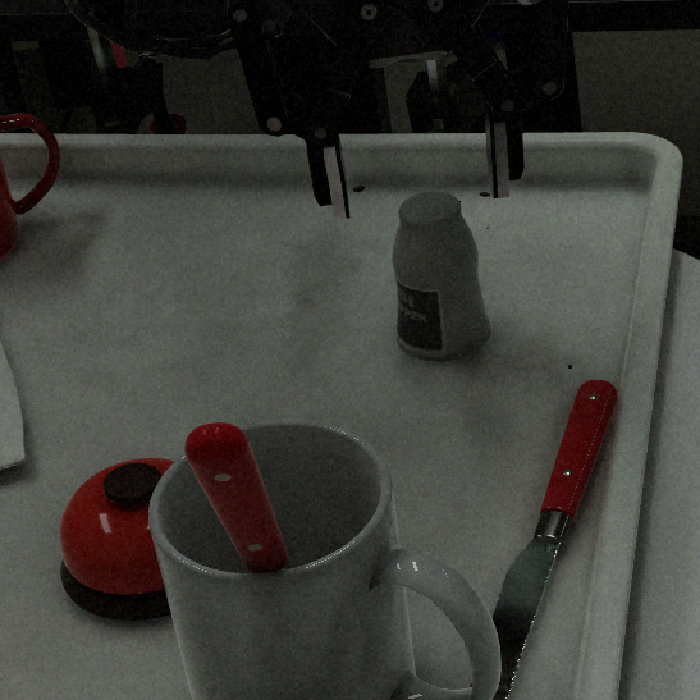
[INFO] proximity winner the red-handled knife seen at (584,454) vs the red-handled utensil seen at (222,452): The red-handled utensil.
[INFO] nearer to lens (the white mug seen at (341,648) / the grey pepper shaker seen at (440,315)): The white mug.
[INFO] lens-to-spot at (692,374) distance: 735 millimeters.
